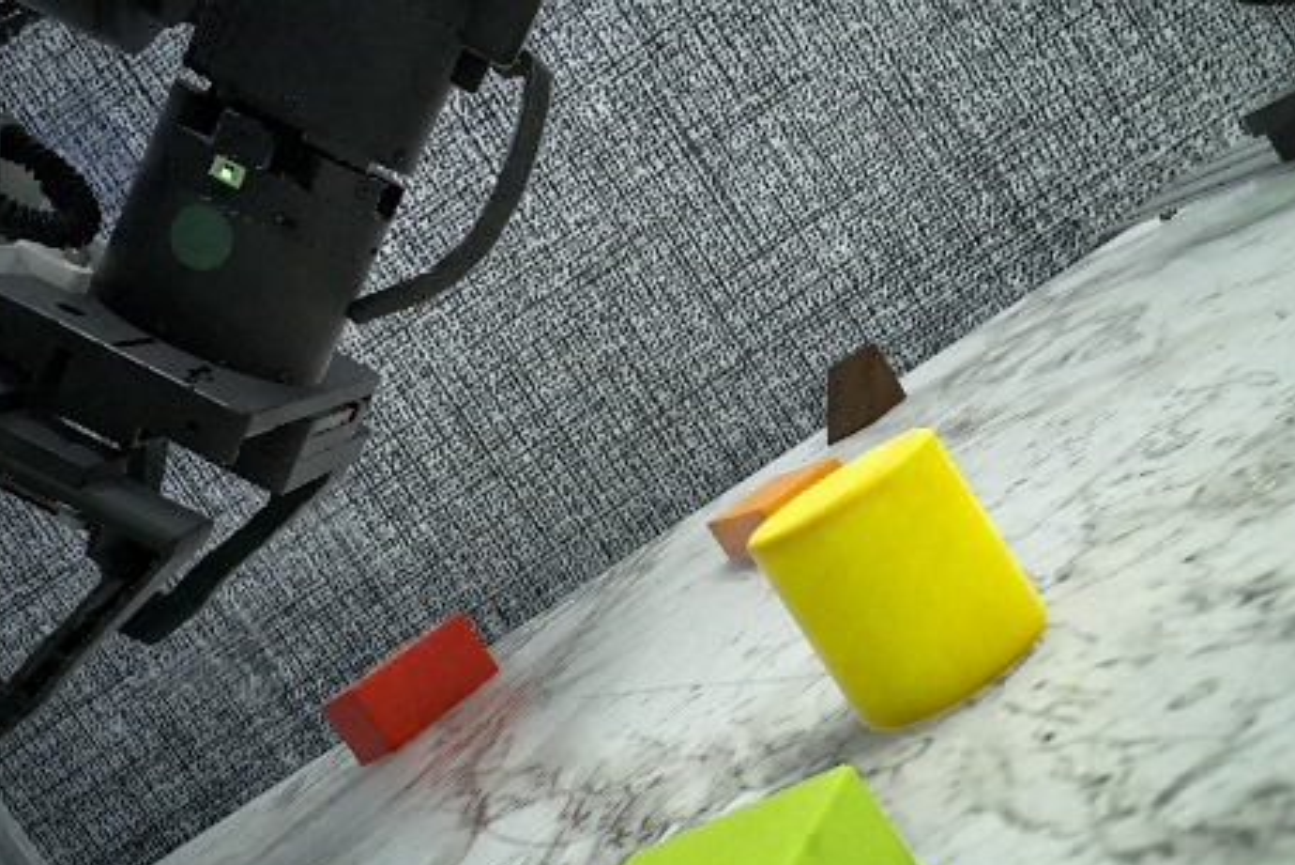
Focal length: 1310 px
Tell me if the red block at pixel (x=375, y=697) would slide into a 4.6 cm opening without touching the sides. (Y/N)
Y
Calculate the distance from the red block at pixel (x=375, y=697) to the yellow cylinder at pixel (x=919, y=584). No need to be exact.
~38 cm
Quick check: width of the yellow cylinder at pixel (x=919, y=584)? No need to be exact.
~3 cm
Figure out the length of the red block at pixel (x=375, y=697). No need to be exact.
~7 cm
